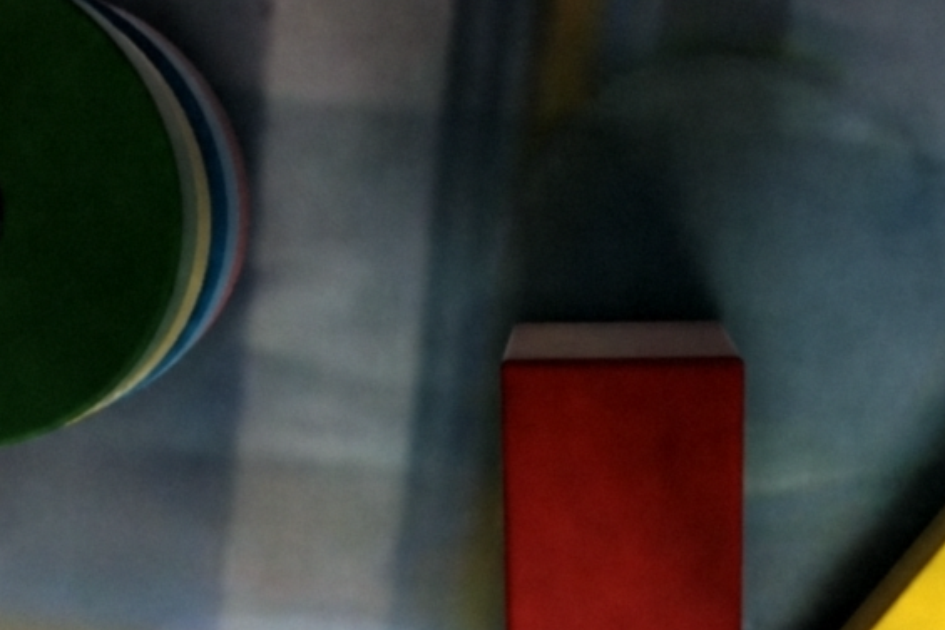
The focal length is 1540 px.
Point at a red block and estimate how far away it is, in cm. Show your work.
Location: (599, 542)
Opposite edges: (505, 614), (742, 614)
Size in the image = 742 - 505 = 237 px
Actual size: about 2.4 cm
Depth = focal length * actual size / size in the image = 1540 * 2.4 / 237 = 15.6 cm
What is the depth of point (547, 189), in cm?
16.9
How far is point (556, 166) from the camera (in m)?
0.17
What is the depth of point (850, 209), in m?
0.17
